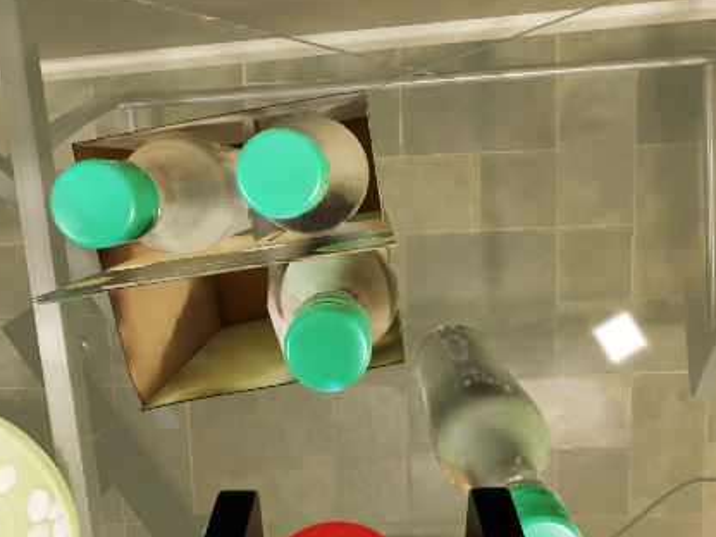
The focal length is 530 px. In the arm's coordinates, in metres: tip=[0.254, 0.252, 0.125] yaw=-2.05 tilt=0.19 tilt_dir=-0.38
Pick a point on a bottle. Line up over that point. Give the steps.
Bottle: at (501, 453)
Where the gripper would land: (366, 348)
Error right in the image ≈ 0.050 m
Error up in the image ≈ -0.031 m
Image right, in the arm's axes = (cos(yaw), sin(yaw)) = (cos(-2.05), sin(-2.05)) = (-0.461, -0.887)
Image up, in the arm's axes = (-sin(yaw), cos(yaw)) = (0.887, -0.461)
Move = error right × image right + error up × image up = 0.050 × (-0.461, -0.887) + (-0.031) × (0.887, -0.461) = (-0.051, -0.030) m
Target = tip + move = (0.254, 0.252) + (-0.051, -0.030) = (0.203, 0.222) m
Length of the move = √((-0.051)² + (-0.030)²) = 0.059 m
Lined up before moving (within 0.02 m)? 0.059 ≥ 0.02, so no
